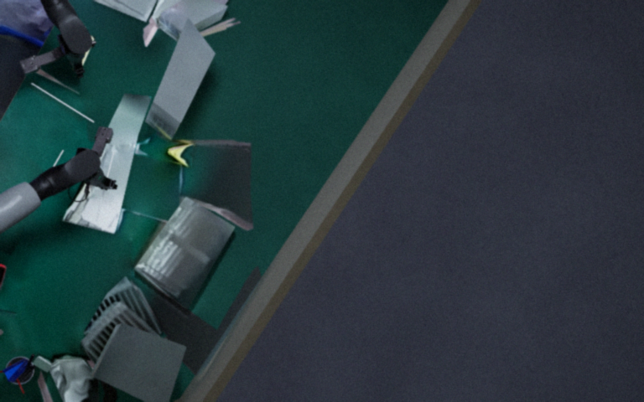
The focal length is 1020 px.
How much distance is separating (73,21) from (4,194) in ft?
1.646

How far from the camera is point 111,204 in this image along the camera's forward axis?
3.089 metres

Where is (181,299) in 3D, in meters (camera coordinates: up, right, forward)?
(-0.296, -0.422, 3.057)

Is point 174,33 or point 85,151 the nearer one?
point 85,151

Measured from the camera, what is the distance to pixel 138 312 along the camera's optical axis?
305.7 cm

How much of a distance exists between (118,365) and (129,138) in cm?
74.6

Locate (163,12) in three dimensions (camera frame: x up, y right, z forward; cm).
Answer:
(57.5, -48.0, 309.5)

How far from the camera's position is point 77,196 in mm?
3066

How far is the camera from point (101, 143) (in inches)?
114.16

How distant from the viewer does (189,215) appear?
309.9 cm

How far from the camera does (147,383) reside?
108.48 inches

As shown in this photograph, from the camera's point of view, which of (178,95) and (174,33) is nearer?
(178,95)

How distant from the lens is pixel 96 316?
302.4 cm

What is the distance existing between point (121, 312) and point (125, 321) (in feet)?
0.091

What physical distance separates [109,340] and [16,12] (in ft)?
4.385

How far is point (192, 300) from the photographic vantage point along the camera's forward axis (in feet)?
10.057

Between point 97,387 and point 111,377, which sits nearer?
point 111,377
